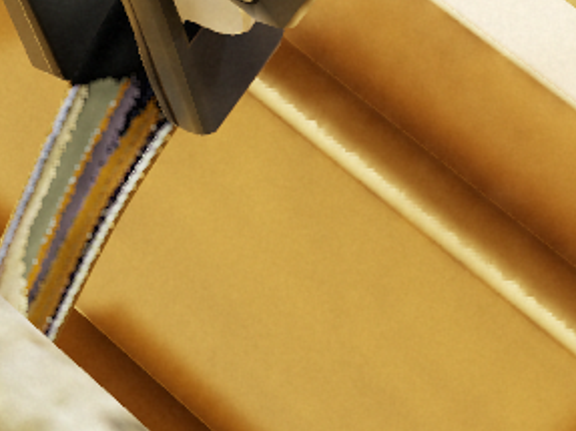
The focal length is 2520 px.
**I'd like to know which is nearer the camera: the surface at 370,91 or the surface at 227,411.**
The surface at 370,91 is the nearer one.

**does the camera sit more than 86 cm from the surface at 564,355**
No.

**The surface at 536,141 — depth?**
Roughly 37.6 cm.

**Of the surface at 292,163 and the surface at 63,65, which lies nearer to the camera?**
The closer one is the surface at 63,65.

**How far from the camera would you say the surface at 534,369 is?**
38.6 cm.

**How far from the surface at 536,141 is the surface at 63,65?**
I'd say 7.4 cm.

